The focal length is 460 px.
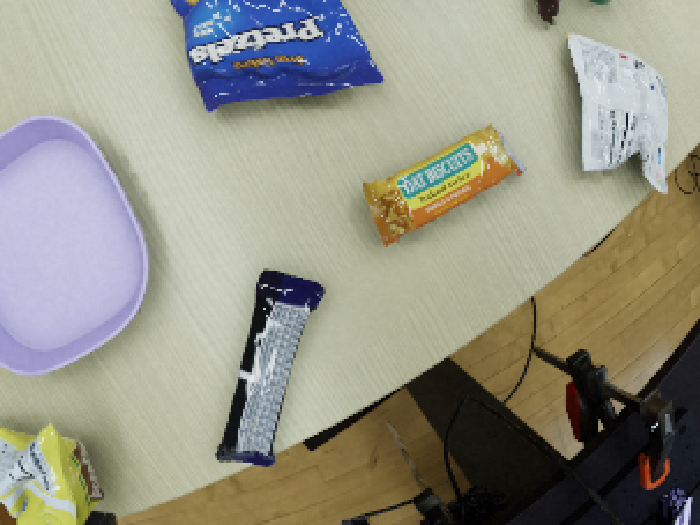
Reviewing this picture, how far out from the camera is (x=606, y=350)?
3.814 ft

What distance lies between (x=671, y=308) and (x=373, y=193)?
1338mm

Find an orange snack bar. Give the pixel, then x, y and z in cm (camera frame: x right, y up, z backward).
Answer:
(456, 172), at (7.5, 6.0, -30.8)

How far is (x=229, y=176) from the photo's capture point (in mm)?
317

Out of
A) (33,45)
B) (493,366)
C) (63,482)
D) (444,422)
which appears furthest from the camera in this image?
(493,366)

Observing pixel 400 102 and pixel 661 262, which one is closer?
pixel 400 102

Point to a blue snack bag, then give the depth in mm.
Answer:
(227, 10), 264 mm

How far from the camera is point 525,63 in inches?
13.17

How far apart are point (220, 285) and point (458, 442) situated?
0.432 m

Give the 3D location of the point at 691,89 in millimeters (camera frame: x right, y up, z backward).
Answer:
(362, 157, -358)

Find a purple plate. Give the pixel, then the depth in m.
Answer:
(56, 225), 0.300 m

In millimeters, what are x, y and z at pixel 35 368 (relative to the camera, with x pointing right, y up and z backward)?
(-236, -90, -286)

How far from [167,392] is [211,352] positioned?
50mm

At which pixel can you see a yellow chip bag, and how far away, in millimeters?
(40, 463), 243 millimeters

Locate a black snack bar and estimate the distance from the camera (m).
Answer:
(255, 433), 0.317 m

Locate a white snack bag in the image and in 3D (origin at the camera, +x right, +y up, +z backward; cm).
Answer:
(615, 91), at (22.4, 12.9, -31.5)

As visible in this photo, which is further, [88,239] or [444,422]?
[444,422]

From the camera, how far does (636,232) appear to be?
114.3cm

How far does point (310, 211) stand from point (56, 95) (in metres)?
0.229

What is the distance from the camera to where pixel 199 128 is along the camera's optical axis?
1.021 ft

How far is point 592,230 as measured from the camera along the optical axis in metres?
0.352

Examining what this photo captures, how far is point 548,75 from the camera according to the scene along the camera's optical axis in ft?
1.108

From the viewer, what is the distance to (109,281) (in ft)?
1.015
